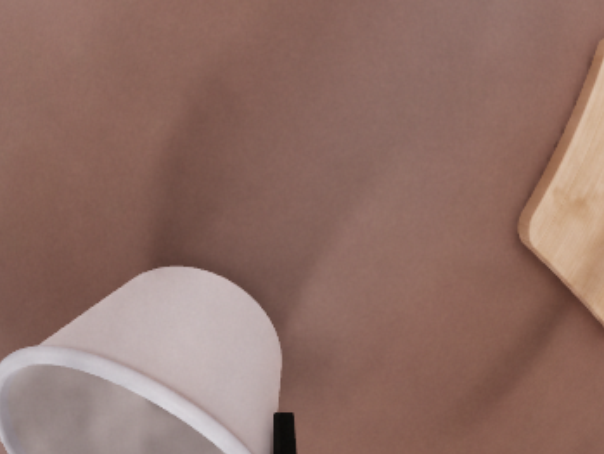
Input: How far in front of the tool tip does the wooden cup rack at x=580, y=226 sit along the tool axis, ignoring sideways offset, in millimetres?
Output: 58 mm
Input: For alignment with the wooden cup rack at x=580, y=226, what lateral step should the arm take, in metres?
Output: 0.182 m right
